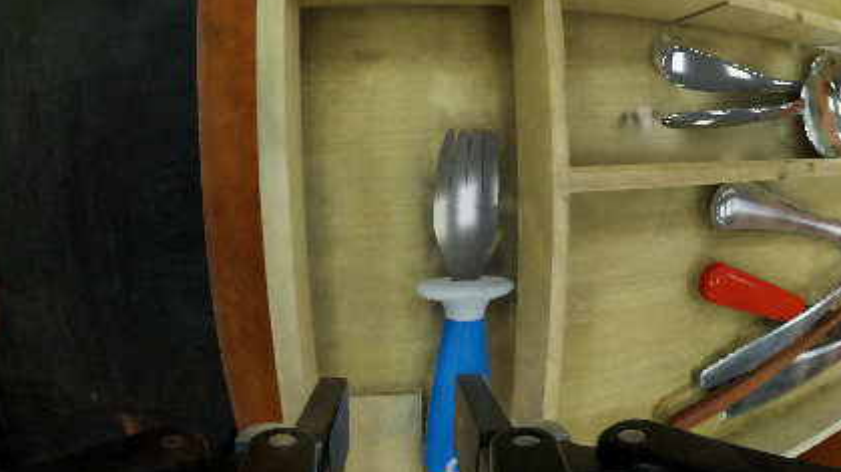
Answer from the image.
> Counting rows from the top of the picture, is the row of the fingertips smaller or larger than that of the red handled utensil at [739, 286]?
larger
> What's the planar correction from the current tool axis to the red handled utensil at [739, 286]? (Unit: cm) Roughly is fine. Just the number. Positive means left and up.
(-14, 2)
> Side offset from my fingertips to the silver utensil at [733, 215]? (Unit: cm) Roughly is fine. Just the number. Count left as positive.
-14
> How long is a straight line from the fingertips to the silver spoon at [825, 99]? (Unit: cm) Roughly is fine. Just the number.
24
